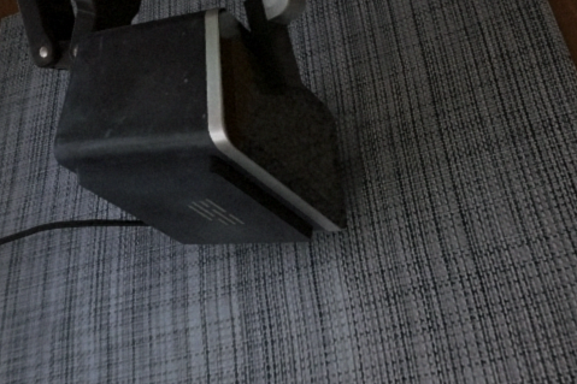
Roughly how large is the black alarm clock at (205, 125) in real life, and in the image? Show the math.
Real span ≈ 12.3 cm
Endpoints: (56, 129), (335, 123)
Span in pixels = √((335 − 56)² + (129 − 123)²) = 279 px
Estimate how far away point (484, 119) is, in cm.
43.2
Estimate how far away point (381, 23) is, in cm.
49.7
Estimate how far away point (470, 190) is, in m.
0.41
